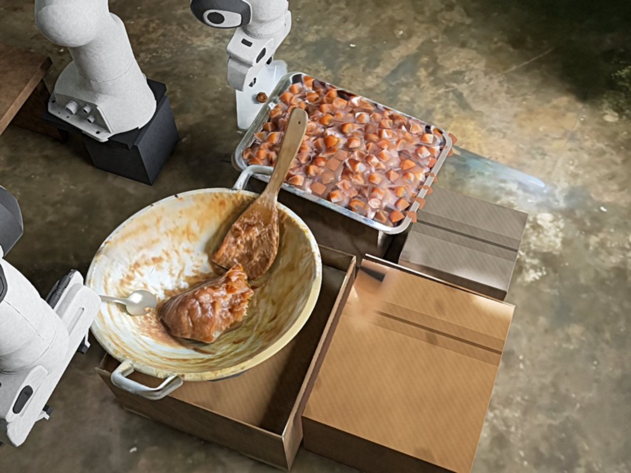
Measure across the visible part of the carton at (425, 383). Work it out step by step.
Real span ~ 27.2 cm
Edge pixels: (327, 349), (488, 405)
Span in the image = sqrt((488 - 327)**2 + (405 - 349)**2) = 170 px
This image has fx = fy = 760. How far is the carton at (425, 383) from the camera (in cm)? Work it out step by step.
Distance from the camera = focal length * real span / span in the image = 760 * 27.2 / 170 = 121.6 cm
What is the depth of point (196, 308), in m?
1.246
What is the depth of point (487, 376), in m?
1.222
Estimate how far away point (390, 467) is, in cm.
125.6
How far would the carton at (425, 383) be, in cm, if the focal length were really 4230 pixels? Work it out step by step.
Distance from the camera = focal length * real span / span in the image = 4230 * 27.2 / 170 = 676.8 cm
